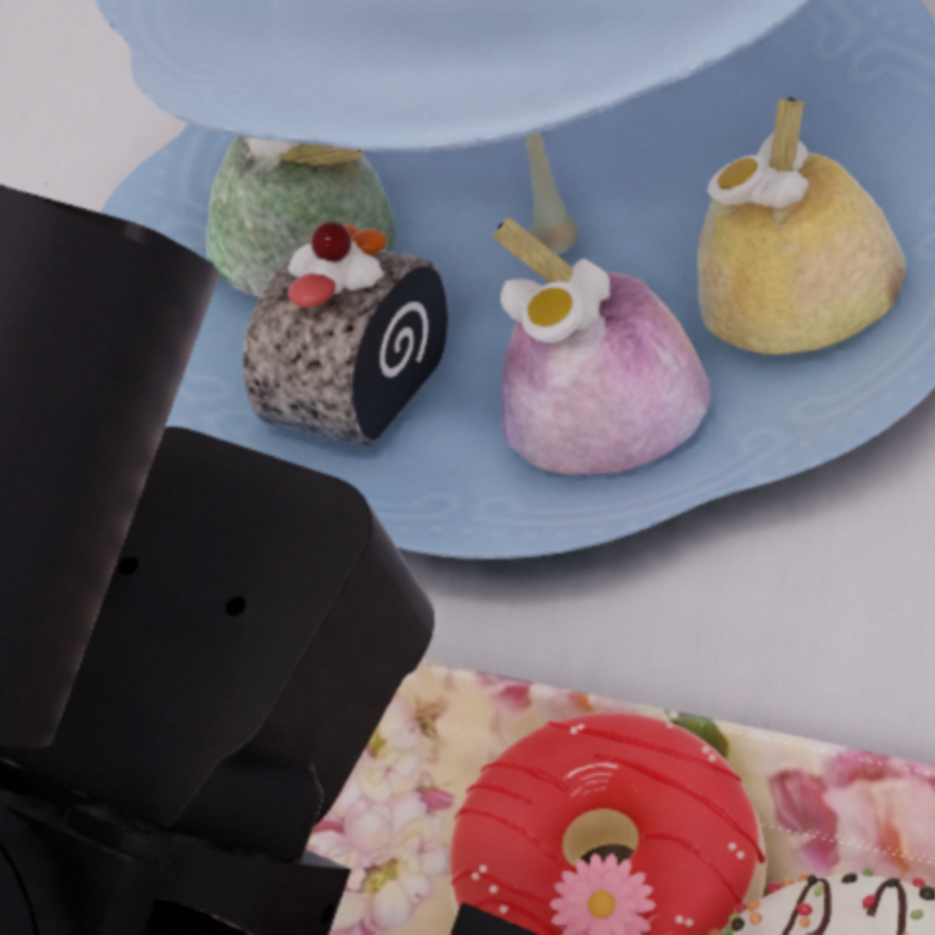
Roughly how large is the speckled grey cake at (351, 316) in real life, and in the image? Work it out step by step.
Real size ≈ 5.6 cm
Opposite edges: (321, 436), (373, 230)
Size in the image = √((373 - 321)² + (436 - 230)²) = 212 px
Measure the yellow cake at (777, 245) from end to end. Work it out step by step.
Real size ≈ 5.5 cm
Opposite edges: (722, 169), (845, 340)
Size in the image = √((845 - 722)² + (340 - 169)²) = 211 px
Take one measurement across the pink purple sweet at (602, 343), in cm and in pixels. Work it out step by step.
Real size ≈ 4.7 cm
Opposite edges: (506, 347), (689, 340)
Size in the image = √((689 - 506)² + (347 - 340)²) = 183 px
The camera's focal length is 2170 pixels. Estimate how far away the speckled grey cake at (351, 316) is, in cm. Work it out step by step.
Depth = focal length · real size / size in the image = 2170 · 5.6 / 212 = 57.3 cm
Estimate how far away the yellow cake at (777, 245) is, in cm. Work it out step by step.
Depth = focal length · real size / size in the image = 2170 · 5.5 / 211 = 56.6 cm
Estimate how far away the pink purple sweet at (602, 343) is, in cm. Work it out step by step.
Depth = focal length · real size / size in the image = 2170 · 4.7 / 183 = 55.7 cm
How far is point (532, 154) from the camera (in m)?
0.60
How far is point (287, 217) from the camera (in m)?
0.60
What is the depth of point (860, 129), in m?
0.63
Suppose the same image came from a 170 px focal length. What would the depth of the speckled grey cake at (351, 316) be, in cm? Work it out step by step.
Depth = focal length · real size / size in the image = 170 · 5.6 / 212 = 4.5 cm
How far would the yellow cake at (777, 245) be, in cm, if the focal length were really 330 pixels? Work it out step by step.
Depth = focal length · real size / size in the image = 330 · 5.5 / 211 = 8.6 cm
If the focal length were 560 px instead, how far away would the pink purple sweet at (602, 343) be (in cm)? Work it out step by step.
Depth = focal length · real size / size in the image = 560 · 4.7 / 183 = 14.4 cm
